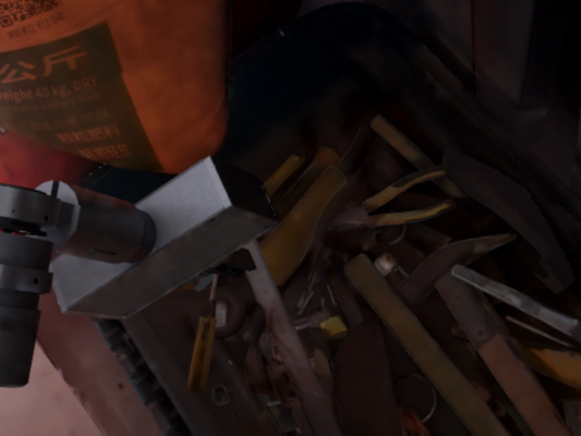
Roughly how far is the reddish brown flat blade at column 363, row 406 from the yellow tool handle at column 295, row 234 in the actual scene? 0.185 m
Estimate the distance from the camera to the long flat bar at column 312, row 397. 0.813 m
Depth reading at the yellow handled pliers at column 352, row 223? 0.931 m
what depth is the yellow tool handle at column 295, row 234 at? 0.923 m
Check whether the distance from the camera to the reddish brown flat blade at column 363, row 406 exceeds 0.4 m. Yes
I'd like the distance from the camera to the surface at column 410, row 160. 0.953 m
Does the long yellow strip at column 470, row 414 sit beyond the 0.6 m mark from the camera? Yes
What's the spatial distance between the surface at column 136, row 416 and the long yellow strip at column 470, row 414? 0.328 m
